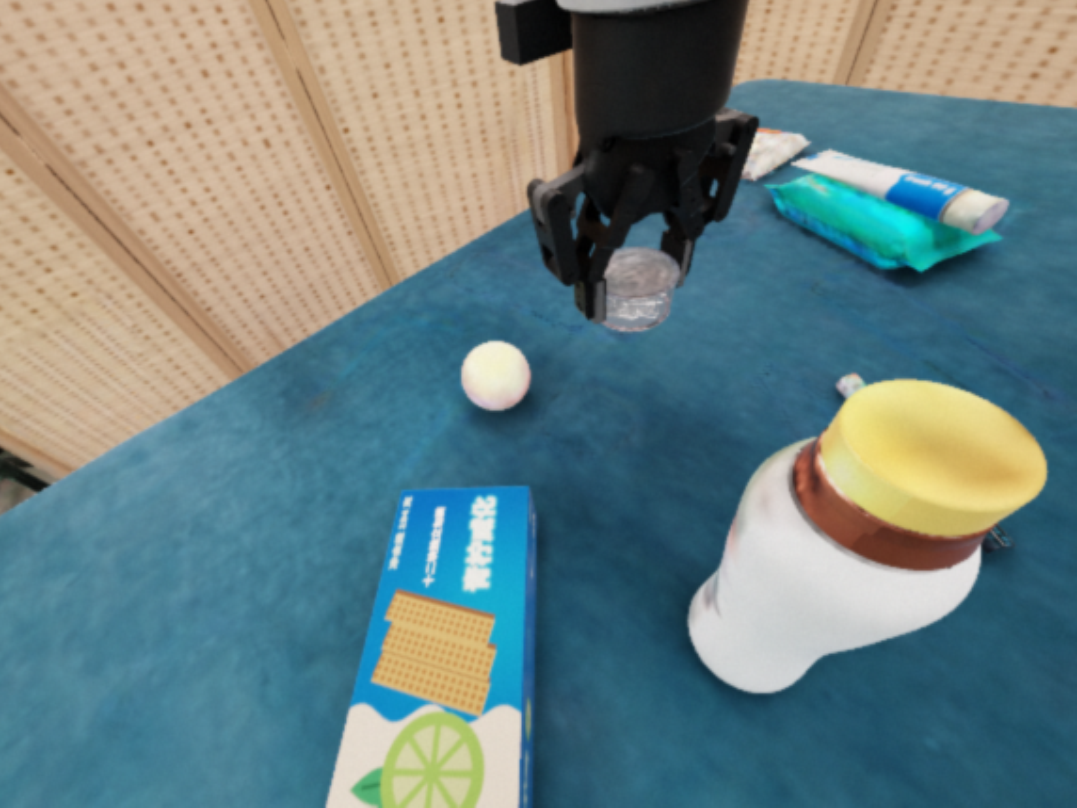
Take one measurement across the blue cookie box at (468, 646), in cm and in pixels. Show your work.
Physical size ~ 10.0 cm
Edge pixels: (365, 645), (534, 648)
Size in pixels = sqrt((534 - 365)**2 + (648 - 645)**2) = 169 px
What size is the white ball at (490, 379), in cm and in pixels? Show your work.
Physical size ~ 6.1 cm
Edge pixels: (470, 400), (519, 352)
Size in pixels = sqrt((519 - 470)**2 + (400 - 352)**2) = 69 px
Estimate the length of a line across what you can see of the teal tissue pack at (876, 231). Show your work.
Physical size ~ 6.2 cm
Edge pixels: (867, 261), (886, 201)
Size in pixels = sqrt((886 - 867)**2 + (261 - 201)**2) = 63 px
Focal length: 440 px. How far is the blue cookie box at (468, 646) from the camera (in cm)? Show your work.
Depth = focal length * physical size / size in pixels = 440 * 10.0 / 169 = 26.0 cm
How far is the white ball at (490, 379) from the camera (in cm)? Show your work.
Depth = focal length * physical size / size in pixels = 440 * 6.1 / 69 = 38.9 cm
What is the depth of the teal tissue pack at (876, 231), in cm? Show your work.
Depth = focal length * physical size / size in pixels = 440 * 6.2 / 63 = 43.3 cm
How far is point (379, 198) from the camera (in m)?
1.11
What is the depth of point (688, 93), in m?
0.19
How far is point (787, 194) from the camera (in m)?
0.50
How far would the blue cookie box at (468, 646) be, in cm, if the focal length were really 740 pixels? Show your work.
Depth = focal length * physical size / size in pixels = 740 * 10.0 / 169 = 43.8 cm
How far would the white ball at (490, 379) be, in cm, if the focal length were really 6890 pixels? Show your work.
Depth = focal length * physical size / size in pixels = 6890 * 6.1 / 69 = 609.1 cm
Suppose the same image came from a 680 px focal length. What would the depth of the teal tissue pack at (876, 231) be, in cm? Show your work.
Depth = focal length * physical size / size in pixels = 680 * 6.2 / 63 = 66.9 cm
